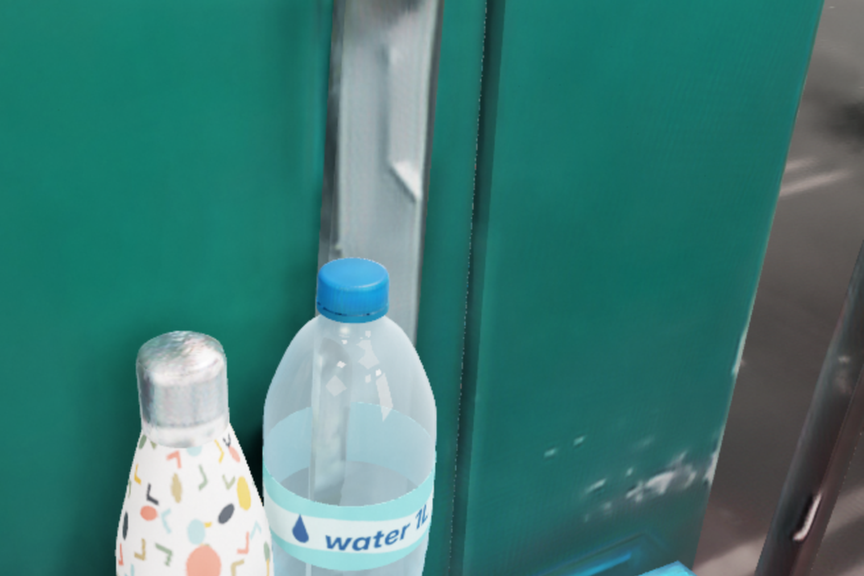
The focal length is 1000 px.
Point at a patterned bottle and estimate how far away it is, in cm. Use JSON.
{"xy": [213, 530], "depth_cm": 40.9}
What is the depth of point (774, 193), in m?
0.62
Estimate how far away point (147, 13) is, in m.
0.37
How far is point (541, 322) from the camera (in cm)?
55.7
